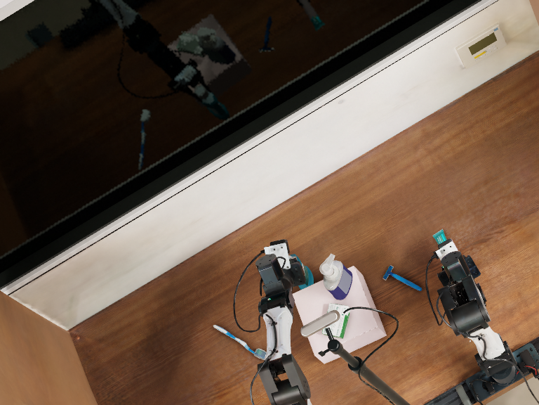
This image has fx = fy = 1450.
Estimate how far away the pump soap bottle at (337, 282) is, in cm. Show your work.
Actual size: about 8.0 cm
Edge pixels: (331, 293), (346, 267)
Size in pixels = sqrt((346 - 331)^2 + (293 - 267)^2) = 30 px
Depth = focal length * actual size / size in pixels = 1450 * 8.0 / 30 = 386.7 cm
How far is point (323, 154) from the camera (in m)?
4.015
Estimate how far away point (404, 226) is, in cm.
401.1
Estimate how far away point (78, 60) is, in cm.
325.3
